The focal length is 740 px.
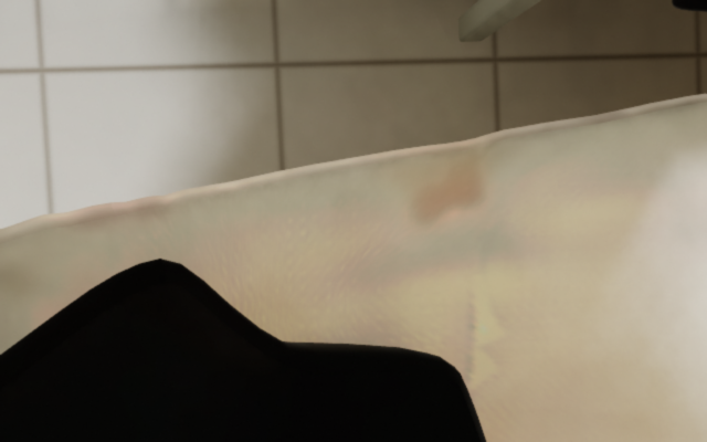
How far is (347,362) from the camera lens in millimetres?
85

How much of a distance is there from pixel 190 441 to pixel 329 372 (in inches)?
0.66

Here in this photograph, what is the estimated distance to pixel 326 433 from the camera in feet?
0.271

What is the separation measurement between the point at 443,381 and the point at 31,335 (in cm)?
4.9

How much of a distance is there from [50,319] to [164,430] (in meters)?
0.019

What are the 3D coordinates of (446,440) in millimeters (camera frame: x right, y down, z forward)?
(12, 27, 91)

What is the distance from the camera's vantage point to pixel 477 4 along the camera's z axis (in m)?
0.949

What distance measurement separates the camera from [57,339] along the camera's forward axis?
0.271 ft

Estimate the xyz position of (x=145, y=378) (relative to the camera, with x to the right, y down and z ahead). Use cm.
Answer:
(-2.3, 1.7, 8.2)

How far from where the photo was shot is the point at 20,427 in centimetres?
7.8

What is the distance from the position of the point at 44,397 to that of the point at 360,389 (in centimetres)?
3.4

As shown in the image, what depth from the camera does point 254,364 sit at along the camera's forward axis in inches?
3.19

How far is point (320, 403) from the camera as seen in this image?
0.083m

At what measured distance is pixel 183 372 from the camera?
8.2cm

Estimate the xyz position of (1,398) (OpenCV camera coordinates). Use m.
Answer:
(-0.038, 0.019, 0.079)

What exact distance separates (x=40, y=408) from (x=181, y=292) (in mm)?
20

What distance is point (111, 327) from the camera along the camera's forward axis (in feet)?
0.276

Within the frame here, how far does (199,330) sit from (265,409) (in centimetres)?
1.2
